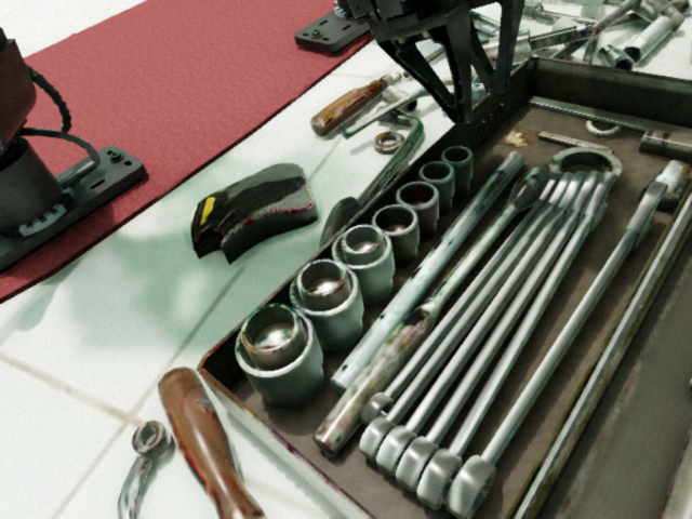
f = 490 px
**Need to know how much deeper the spot at (x=501, y=40) is than the spot at (x=474, y=434).**
0.054 metres.

**what depth is the spot at (x=460, y=387) at**
0.261 metres.

**Work out how far the spot at (x=2, y=190) is from the camera's viewpoint.**
0.391 metres.

**which one is more distant the spot at (x=521, y=447) or the spot at (x=234, y=242)**
The spot at (x=234, y=242).

**Less than 0.12 metres between the lens and the spot at (x=495, y=481)?**
No.

**Give an estimate of the distance between the spot at (x=2, y=190) and the spot at (x=495, y=481).**
0.412 metres.

**Taking depth into account, what's the distance between the spot at (x=521, y=447) and the spot at (x=234, y=242)?**
0.244 metres.

